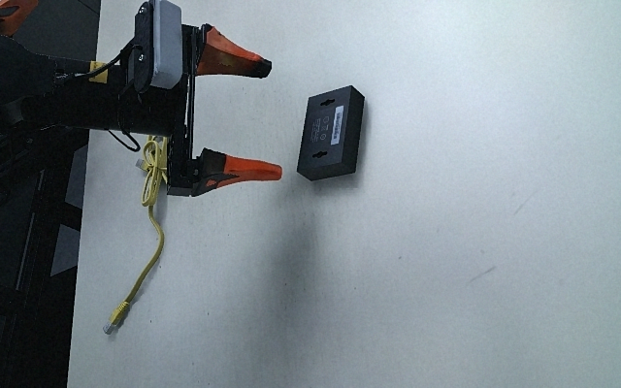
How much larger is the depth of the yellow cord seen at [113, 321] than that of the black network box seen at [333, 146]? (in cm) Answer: The camera's distance to the yellow cord seen at [113, 321] is greater than its distance to the black network box seen at [333, 146] by 12.4 centimetres.
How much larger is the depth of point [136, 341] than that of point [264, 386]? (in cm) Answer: The camera's distance to point [136, 341] is greater than its distance to point [264, 386] by 13.2 centimetres.
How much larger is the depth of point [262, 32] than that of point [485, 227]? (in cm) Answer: The camera's distance to point [262, 32] is greater than its distance to point [485, 227] by 28.9 centimetres.
